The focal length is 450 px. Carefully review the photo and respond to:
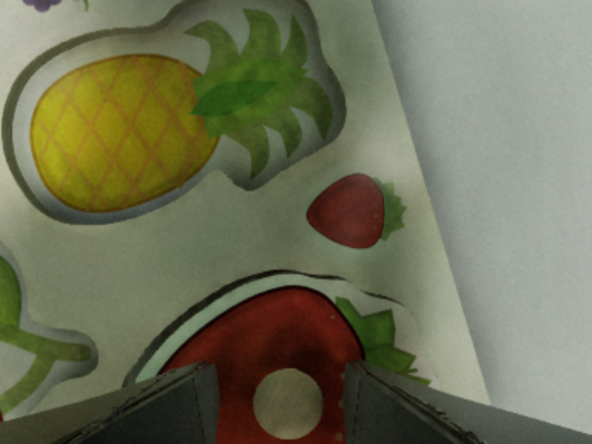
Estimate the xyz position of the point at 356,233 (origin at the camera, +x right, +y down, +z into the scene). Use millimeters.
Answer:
(12, 2, 91)

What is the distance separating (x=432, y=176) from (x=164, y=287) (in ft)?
0.20

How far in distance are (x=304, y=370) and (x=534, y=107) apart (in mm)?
75

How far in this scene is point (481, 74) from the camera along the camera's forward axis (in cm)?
9.8

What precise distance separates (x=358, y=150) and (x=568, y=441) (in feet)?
0.22

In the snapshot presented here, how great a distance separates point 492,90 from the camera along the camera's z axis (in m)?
0.10

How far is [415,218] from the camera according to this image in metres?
0.09

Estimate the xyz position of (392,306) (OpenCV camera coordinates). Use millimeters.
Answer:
(19, 17, 91)

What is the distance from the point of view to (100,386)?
0.09 metres

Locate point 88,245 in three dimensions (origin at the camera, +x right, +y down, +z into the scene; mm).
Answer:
(-43, 5, 93)

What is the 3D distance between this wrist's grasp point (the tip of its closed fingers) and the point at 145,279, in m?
0.03

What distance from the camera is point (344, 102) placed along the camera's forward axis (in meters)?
0.09

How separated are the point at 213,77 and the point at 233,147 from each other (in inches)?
0.59

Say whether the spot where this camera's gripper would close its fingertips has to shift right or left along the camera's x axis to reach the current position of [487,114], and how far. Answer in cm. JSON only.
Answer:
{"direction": "right", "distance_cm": 4.5}

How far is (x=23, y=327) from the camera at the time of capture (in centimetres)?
9.7

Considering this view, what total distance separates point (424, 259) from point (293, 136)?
0.121 feet

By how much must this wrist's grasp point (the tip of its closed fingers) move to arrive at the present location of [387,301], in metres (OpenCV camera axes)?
(0.022, -0.008, 0.006)

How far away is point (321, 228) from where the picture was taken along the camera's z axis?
3.59 inches

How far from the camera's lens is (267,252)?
92mm

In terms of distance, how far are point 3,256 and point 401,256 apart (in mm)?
84

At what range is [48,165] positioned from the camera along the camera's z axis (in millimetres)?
96
